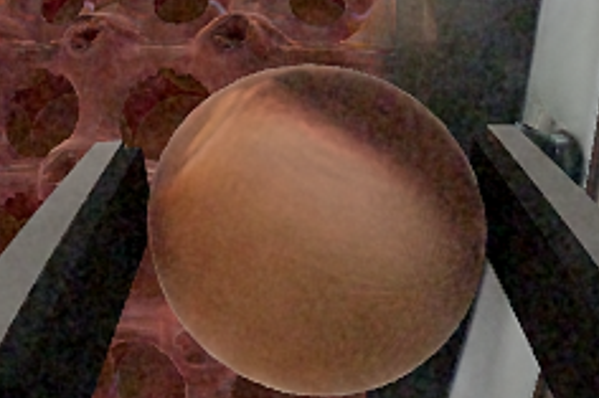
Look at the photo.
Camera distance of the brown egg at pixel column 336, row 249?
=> Seen from the camera, the brown egg at pixel column 336, row 249 lies at a depth of 2 inches.
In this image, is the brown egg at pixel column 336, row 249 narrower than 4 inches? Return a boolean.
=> true
